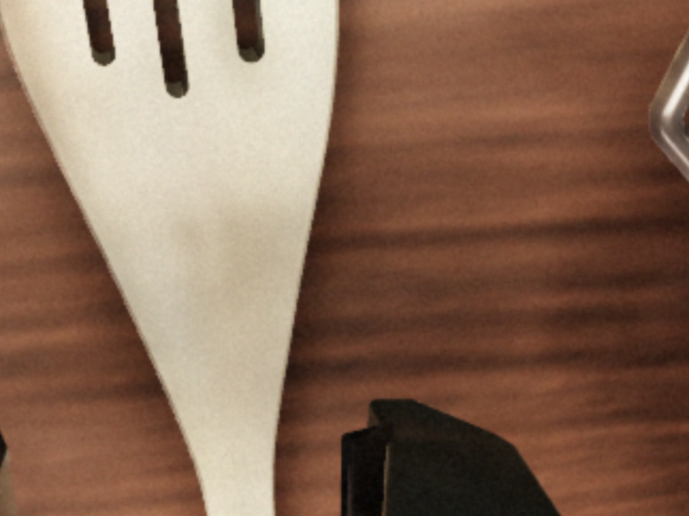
Of the point at <438, 291> and the point at <289, 67>, the one nearer the lens is the point at <289, 67>.
Of the point at <389, 433> and the point at <97, 406>, the one nearer the lens is the point at <389, 433>.
Of the point at <615, 404> and the point at <370, 15>, the one nearer the lens is the point at <370, 15>.
